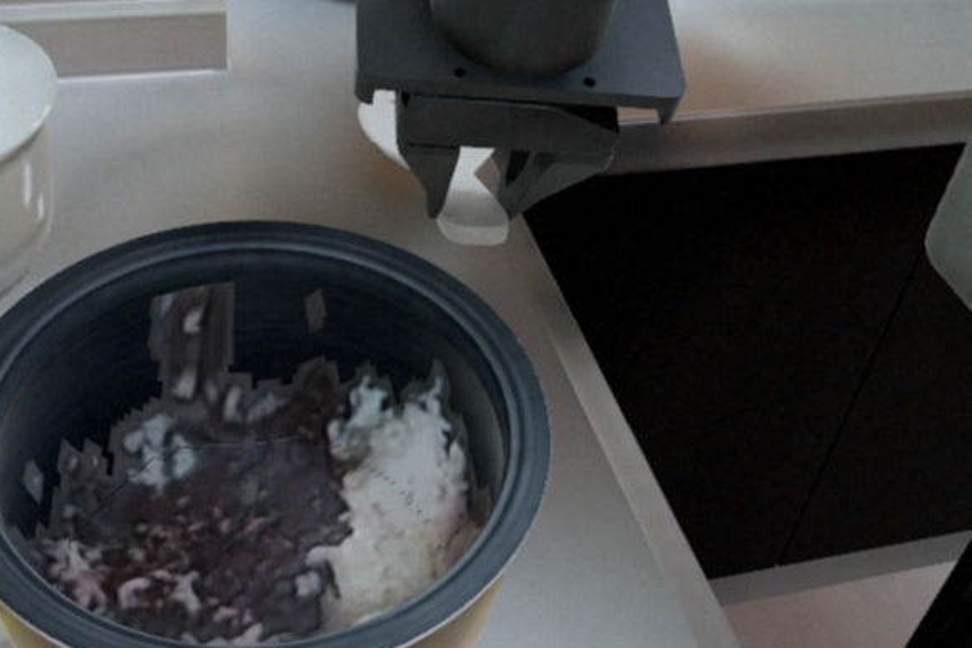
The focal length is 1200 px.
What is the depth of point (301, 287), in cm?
56.9
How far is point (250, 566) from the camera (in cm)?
55.6
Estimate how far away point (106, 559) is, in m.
0.561
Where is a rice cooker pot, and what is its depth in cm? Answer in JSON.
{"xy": [188, 350], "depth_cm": 58.7}
